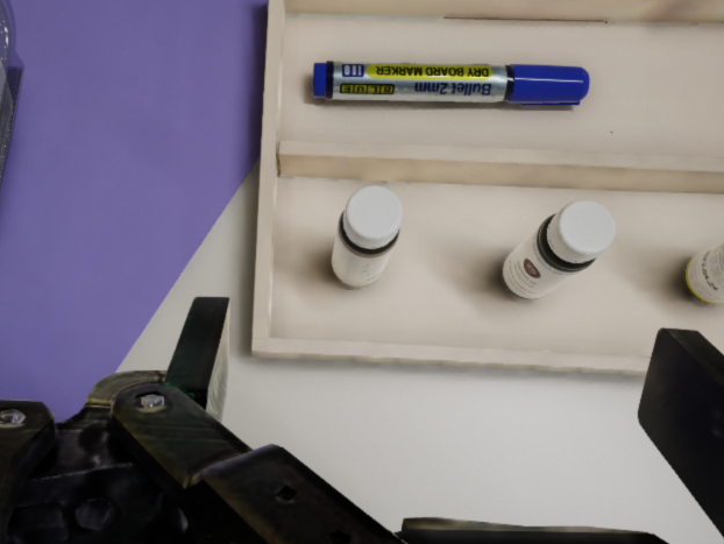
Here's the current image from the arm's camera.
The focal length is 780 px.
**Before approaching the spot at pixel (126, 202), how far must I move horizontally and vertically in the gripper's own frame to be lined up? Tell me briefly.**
Move 11.2 cm left and 3.7 cm down.

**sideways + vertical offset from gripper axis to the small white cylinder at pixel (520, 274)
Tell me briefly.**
Move the gripper 6.6 cm right and 5.3 cm down.

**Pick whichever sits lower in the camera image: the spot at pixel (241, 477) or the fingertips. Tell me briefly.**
The spot at pixel (241, 477) is lower in the camera image.

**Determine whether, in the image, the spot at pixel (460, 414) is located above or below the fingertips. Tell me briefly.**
In the image, the spot at pixel (460, 414) is below the fingertips.

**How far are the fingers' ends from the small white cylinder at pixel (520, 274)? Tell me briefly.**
roughly 18.0 cm

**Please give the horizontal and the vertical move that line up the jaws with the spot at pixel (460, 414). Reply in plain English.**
4.4 cm right and 11.6 cm down to line up with the spot at pixel (460, 414).

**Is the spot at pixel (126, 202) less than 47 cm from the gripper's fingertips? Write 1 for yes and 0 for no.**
1

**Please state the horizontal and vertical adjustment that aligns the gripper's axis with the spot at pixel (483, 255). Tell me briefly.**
Move the gripper 5.8 cm right and 5.7 cm down.

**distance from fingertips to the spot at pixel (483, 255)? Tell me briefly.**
About 20.7 cm from the spot at pixel (483, 255).

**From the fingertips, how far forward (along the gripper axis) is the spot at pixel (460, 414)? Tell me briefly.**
Around 14.9 cm forward.

